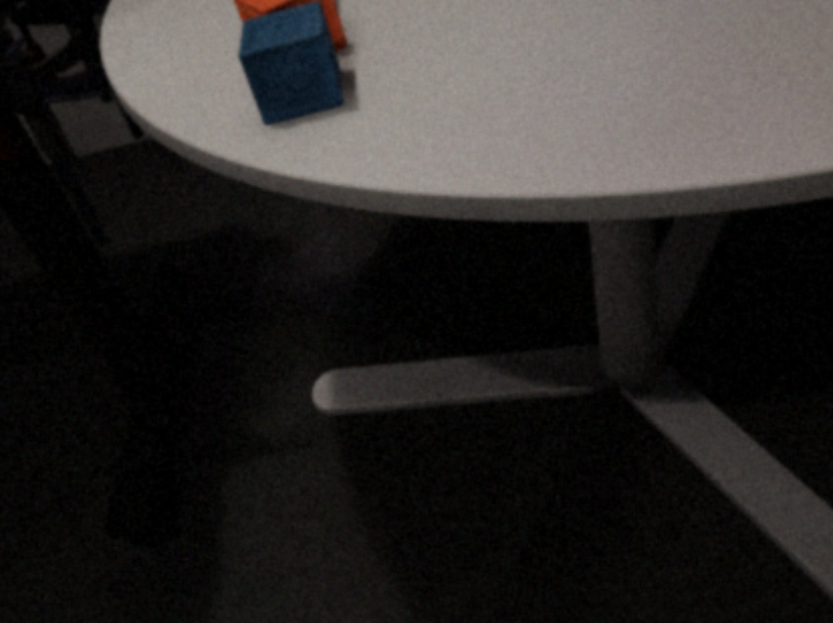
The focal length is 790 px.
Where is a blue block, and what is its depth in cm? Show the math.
Position in the image: (303, 61)
Edges: (274, 12), (304, 115)
Size in pixels = √((304 − 274)² + (115 − 12)²) = 107 px
Real size ≈ 7.4 cm
Distance = focal length × real size ÷ size in pixels = 790 × 7.4 ÷ 107 = 54.6 cm
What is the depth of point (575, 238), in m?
1.45
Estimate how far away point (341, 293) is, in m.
1.49
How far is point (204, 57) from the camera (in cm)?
63.6
